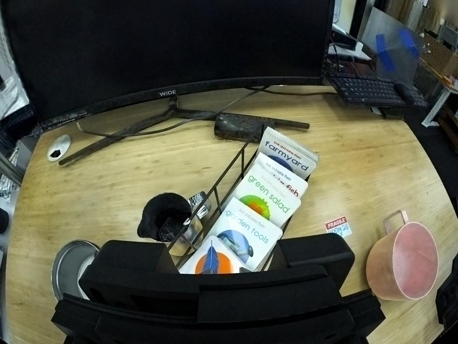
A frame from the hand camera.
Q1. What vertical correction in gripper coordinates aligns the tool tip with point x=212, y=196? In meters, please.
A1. Down: 0.038 m

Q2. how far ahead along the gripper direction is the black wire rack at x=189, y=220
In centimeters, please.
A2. 6.9 cm

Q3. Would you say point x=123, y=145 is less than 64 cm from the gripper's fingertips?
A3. Yes

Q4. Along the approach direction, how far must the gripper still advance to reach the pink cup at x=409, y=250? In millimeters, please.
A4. 55 mm

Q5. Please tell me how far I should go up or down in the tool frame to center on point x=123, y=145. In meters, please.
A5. Up: 0.033 m

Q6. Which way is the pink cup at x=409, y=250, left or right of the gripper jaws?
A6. Right

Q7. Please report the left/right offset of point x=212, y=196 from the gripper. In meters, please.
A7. Left: 0.019 m

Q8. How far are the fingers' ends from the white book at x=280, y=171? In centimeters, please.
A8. 17.7 cm

